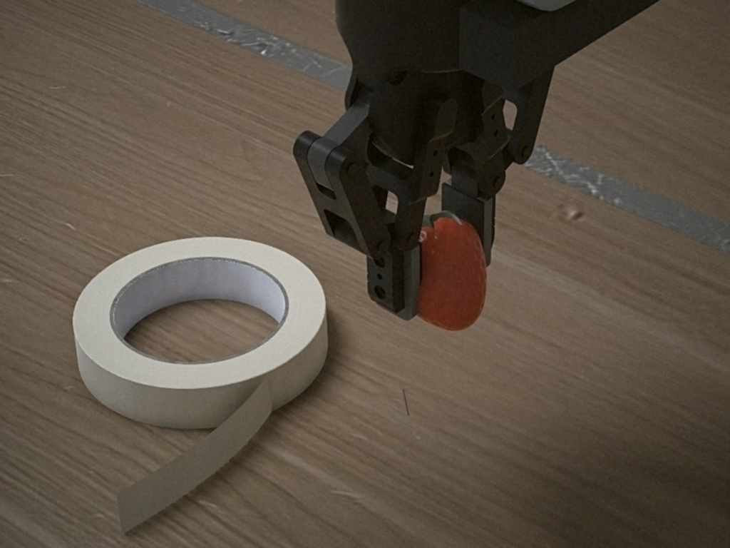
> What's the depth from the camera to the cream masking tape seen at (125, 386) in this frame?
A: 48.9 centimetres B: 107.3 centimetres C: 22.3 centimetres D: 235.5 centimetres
B
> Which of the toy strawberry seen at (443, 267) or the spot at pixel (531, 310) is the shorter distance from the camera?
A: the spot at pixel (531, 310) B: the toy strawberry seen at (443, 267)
B
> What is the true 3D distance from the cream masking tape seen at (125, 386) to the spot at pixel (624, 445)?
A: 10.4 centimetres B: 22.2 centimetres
B
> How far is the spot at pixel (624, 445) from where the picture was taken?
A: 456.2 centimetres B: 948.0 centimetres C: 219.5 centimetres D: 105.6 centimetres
D
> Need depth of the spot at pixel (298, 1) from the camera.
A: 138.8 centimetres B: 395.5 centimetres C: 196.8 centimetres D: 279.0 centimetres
A
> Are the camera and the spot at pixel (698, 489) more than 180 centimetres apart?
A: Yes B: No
B
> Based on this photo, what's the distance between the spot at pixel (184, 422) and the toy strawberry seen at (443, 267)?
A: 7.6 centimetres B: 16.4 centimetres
B
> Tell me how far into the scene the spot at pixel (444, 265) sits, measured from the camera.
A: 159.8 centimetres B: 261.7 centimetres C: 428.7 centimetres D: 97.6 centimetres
D
